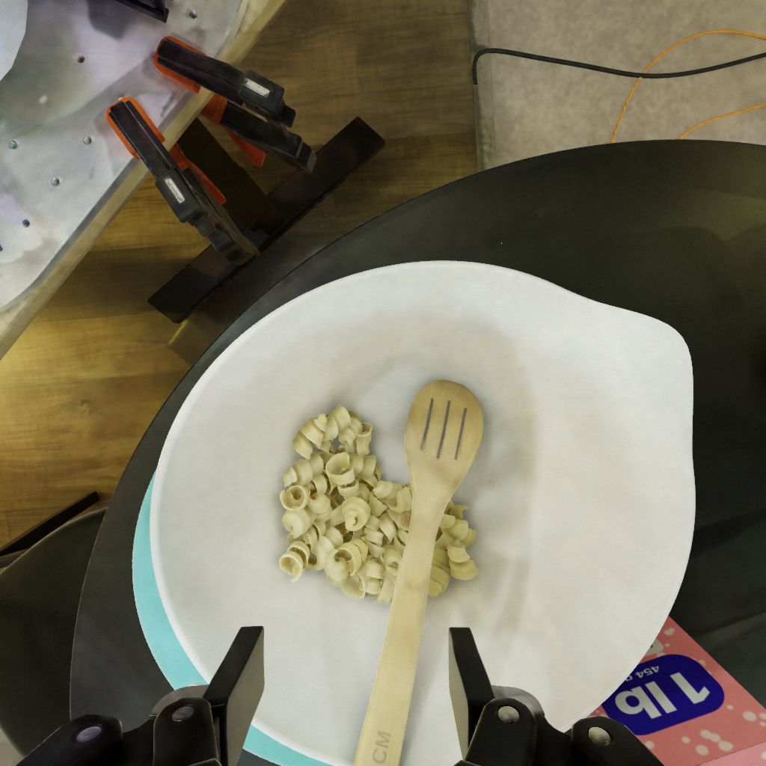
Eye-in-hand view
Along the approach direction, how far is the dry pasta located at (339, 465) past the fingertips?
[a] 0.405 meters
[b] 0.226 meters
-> b
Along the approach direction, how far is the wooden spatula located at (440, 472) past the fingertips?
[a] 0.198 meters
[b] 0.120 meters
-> a
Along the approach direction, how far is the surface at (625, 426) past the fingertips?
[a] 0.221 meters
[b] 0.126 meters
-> b
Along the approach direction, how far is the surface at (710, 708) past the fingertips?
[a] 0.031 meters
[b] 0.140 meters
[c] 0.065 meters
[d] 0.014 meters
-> b
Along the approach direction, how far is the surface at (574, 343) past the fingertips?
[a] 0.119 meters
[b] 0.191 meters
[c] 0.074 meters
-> a
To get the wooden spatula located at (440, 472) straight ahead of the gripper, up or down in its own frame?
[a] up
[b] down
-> a
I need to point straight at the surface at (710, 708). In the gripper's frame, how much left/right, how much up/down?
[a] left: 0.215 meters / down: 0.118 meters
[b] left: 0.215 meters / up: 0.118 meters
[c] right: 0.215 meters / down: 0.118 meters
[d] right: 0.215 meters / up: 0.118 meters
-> c
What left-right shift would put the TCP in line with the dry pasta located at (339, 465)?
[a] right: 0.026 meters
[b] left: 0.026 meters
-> b
